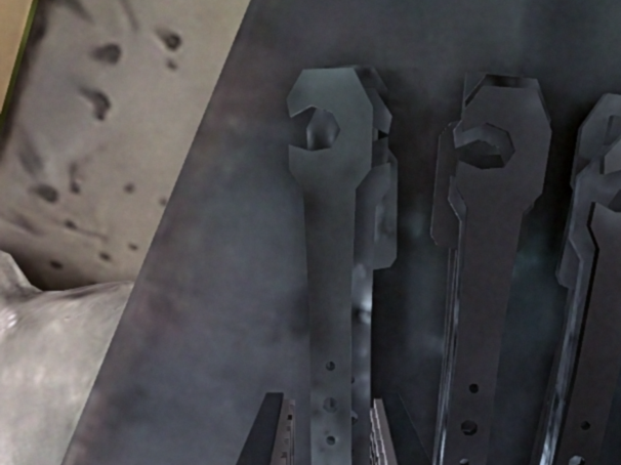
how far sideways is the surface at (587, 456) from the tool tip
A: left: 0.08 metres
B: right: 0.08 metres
B
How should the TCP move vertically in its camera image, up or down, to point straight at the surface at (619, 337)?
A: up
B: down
A
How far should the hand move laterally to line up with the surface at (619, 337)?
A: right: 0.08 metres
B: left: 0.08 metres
A
